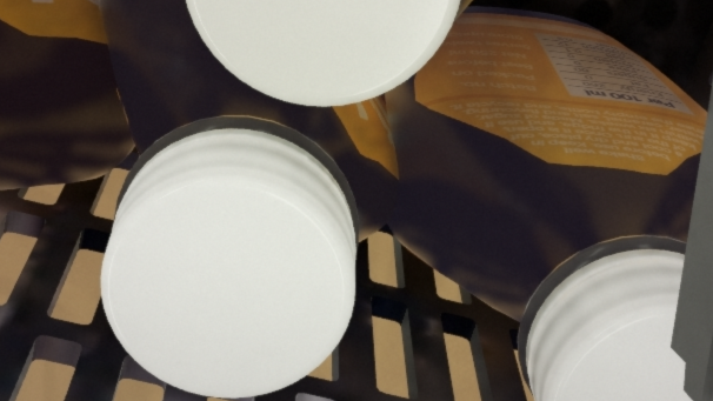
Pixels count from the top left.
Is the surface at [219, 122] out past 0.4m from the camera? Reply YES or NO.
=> NO
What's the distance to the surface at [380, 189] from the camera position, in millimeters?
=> Its depth is about 230mm.
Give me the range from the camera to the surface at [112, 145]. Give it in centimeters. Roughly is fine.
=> Approximately 23cm.
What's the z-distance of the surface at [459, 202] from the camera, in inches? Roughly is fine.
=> I'd say 9in.
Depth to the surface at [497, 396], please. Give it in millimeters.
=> 226mm or so.
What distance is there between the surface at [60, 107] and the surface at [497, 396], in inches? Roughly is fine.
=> That's roughly 4in.
